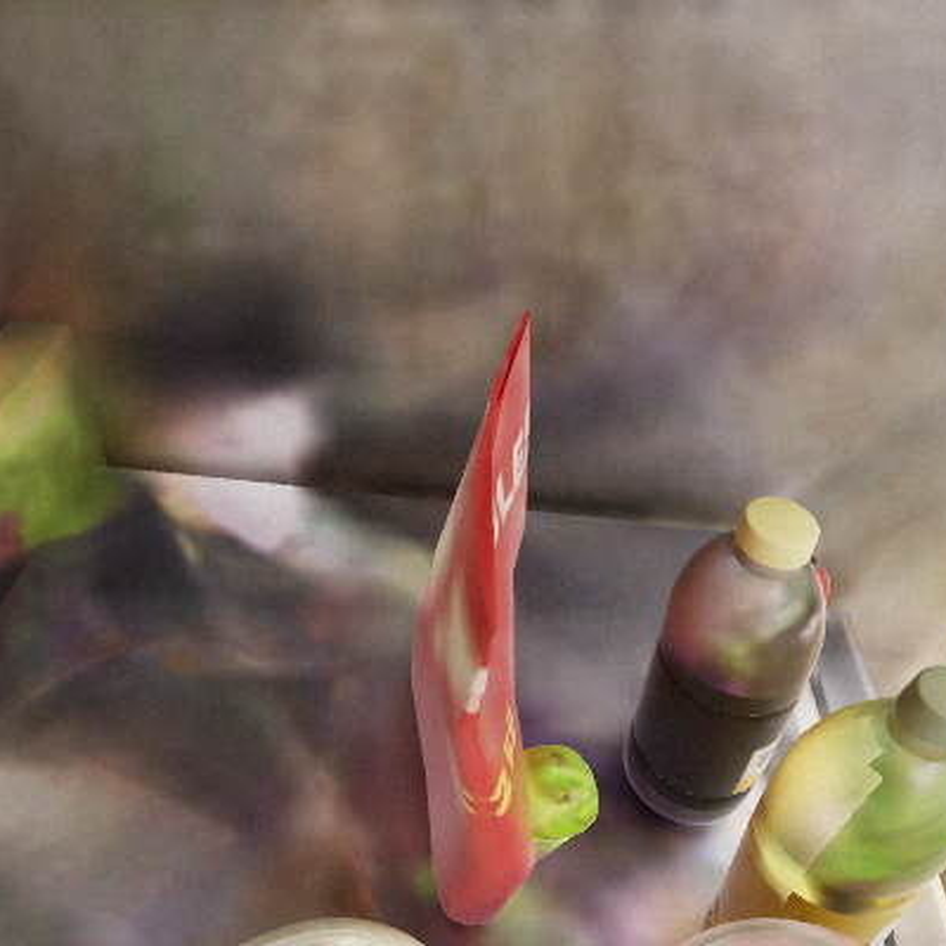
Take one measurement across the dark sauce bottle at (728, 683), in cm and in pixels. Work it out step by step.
True size ≈ 8.8 cm
Endpoints: (650, 657), (796, 706)
Size in pixels = √((796 − 650)² + (706 − 657)²) = 154 px
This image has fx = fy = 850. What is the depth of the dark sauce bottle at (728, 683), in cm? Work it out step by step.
Distance from the camera = focal length × true size ÷ size in pixels = 850 × 8.8 ÷ 154 = 48.6 cm
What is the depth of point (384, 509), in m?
0.772
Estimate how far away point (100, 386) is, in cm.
74.9
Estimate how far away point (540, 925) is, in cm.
51.3
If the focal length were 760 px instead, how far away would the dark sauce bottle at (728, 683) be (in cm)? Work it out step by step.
Distance from the camera = focal length × true size ÷ size in pixels = 760 × 8.8 ÷ 154 = 43.4 cm
